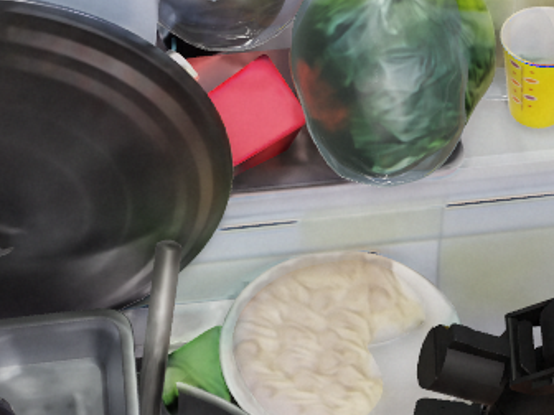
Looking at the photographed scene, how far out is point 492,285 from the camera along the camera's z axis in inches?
78.25

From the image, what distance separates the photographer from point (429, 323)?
187.9cm

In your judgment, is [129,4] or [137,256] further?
[137,256]

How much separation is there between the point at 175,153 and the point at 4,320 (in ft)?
0.861

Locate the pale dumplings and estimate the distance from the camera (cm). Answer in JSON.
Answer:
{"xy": [292, 348], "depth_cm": 183.1}

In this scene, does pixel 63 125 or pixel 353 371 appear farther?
pixel 353 371

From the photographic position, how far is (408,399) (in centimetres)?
183.2

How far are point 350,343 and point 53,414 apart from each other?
1.019 feet

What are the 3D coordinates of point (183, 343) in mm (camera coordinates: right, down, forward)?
(-99, 144, 1897)

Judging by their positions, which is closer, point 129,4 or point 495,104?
point 129,4

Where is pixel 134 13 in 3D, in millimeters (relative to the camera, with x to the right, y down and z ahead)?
(-130, -177, 1635)

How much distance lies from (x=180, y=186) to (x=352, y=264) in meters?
0.255

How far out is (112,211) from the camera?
1743mm

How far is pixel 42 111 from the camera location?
162.5cm

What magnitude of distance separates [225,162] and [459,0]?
28.4 cm

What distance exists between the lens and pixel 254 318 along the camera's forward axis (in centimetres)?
186.2

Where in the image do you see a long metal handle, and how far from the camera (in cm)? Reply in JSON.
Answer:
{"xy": [162, 331], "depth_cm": 175.4}

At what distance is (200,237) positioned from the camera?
182.6 centimetres

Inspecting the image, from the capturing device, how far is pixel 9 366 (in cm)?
181.2
